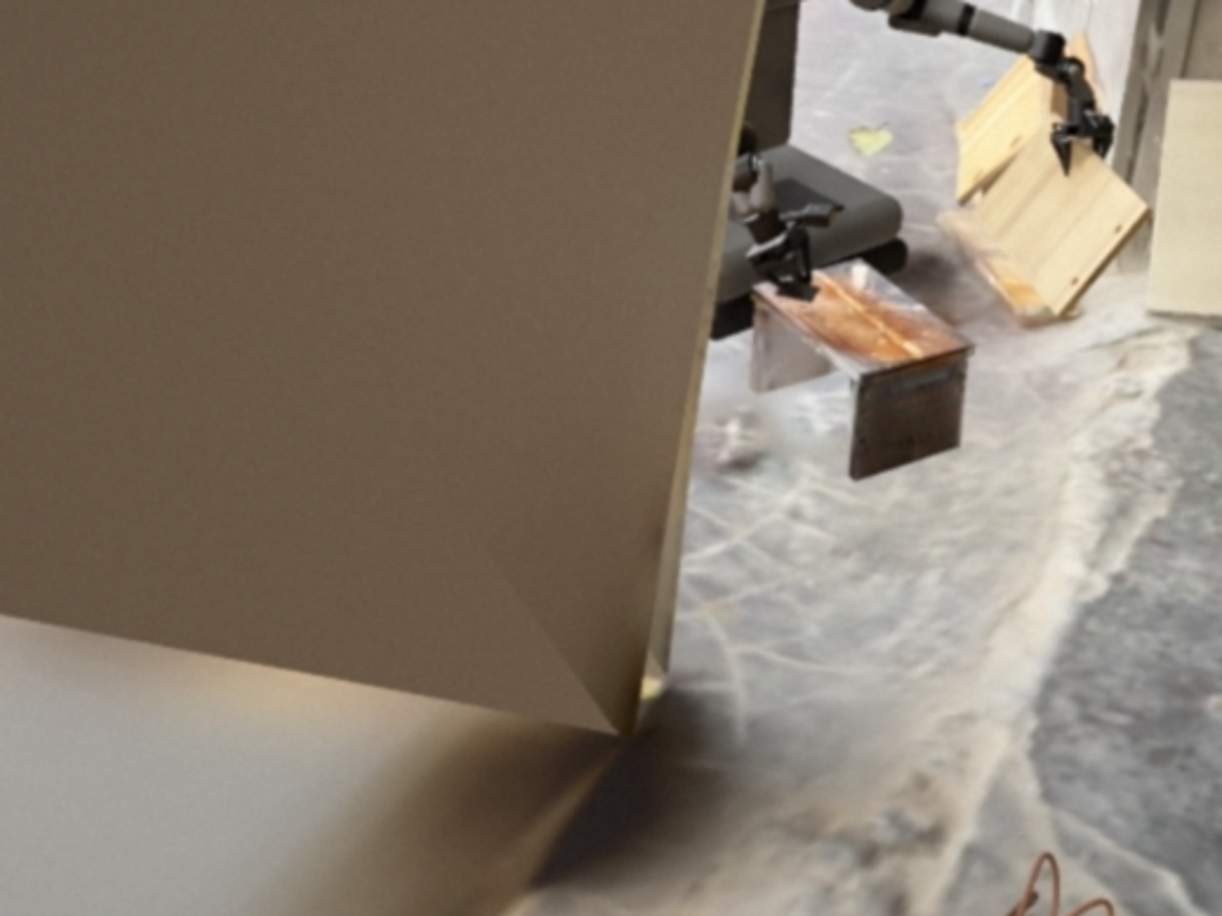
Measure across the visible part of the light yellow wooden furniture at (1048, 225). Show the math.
True size ≈ 26.1 cm
Edge pixels: (1012, 262), (1108, 166)
Size in the image = √((1108 - 1012)² + (262 - 166)²) = 136 px
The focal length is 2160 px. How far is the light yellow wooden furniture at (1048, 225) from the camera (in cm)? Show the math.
Depth = focal length × true size / size in the image = 2160 × 26.1 / 136 = 414.5 cm
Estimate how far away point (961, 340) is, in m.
3.500
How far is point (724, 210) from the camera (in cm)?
261.8
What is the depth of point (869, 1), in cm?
375.2
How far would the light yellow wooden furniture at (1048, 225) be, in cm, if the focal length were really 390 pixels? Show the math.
Depth = focal length × true size / size in the image = 390 × 26.1 / 136 = 74.8 cm
